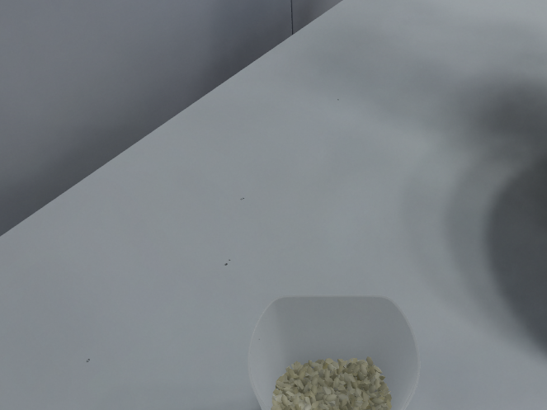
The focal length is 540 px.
Can you tell me which is farther away, the translucent container near (304, 368) or point (294, 162)? Answer in JSON.
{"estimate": "point (294, 162)"}
Tell me how far into the scene point (313, 394) sits, measured from the camera. Report lengths in mm. Answer in JSON.
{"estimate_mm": 251}
Report the point-to-point distance between the translucent container near (304, 368) and point (80, 325). Report lengths in mm. Answer in JSON.
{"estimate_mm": 140}
Estimate the camera's range to point (129, 128). Report lengths in mm. Answer in JSON.
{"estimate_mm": 510}
More than 300 mm between the camera and point (70, 191)? Answer in JSON.
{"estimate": true}
So how far away from us is point (242, 89) in this picture, in mm? Answer in JSON.
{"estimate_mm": 482}
Estimate the distance from the camera to point (49, 382). Report lengths in mm. Answer in JSON.
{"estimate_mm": 297}
How far does the camera sit from point (80, 325), in mm? Answer in JSON.
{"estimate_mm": 321}
